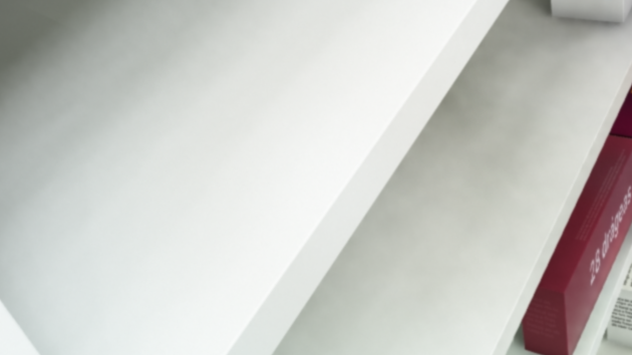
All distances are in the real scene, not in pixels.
### Distance, the point at (280, 98) to the point at (398, 353)? Roughly is fine.
About 14 centimetres.

### How far away does the point at (504, 325) sit from the point where this was shot? Roughly is fine.
About 34 centimetres.

### hey which is further back, the point at (467, 259) or the point at (8, 153)
The point at (467, 259).

### Quick one: depth of the point at (533, 108)? Roughly is fine.
About 43 centimetres.

### Need depth of the point at (280, 98) from the camera. Roughly is fine.
About 24 centimetres.

### Given the point at (398, 353) and the point at (228, 211), return the one closer to the camera.
The point at (228, 211).

### how far apart the point at (533, 108) and the point at (8, 153)
Roughly is fine.
About 27 centimetres.

